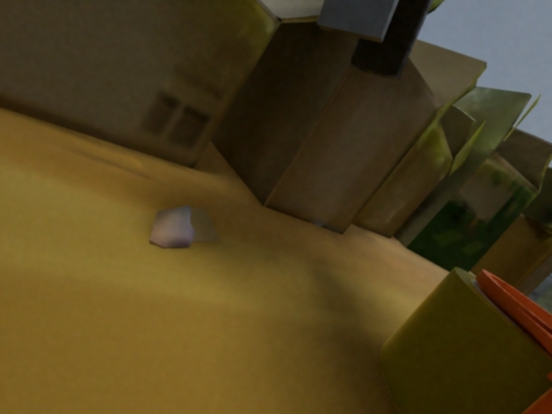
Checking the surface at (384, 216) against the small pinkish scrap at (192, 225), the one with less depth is the small pinkish scrap at (192, 225).
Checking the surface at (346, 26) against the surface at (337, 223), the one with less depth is the surface at (346, 26).
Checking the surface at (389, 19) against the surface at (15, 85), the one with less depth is the surface at (389, 19).
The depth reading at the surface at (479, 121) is 45.9cm.
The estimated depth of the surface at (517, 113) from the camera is 41.8cm.
